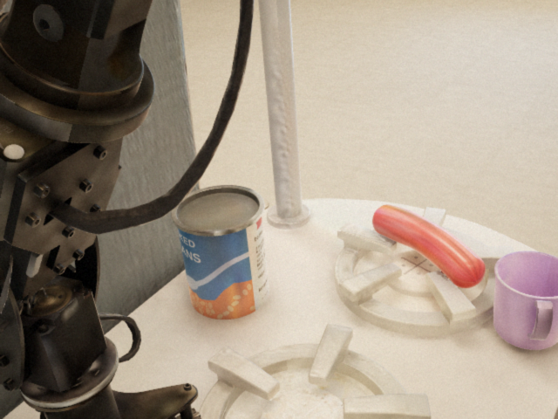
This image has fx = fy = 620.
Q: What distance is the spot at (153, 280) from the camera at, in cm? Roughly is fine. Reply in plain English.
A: Roughly 58 cm from the viewpoint.
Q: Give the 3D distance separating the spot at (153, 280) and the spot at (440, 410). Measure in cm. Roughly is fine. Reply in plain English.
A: Roughly 30 cm.
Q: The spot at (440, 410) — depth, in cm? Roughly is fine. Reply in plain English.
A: Roughly 38 cm from the viewpoint.
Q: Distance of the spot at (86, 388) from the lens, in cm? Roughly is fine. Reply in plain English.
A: About 24 cm from the camera.
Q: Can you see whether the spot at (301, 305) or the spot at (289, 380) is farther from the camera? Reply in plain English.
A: That would be the spot at (301, 305).
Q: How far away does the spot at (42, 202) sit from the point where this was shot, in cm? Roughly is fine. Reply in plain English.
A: The spot at (42, 202) sits about 17 cm away.
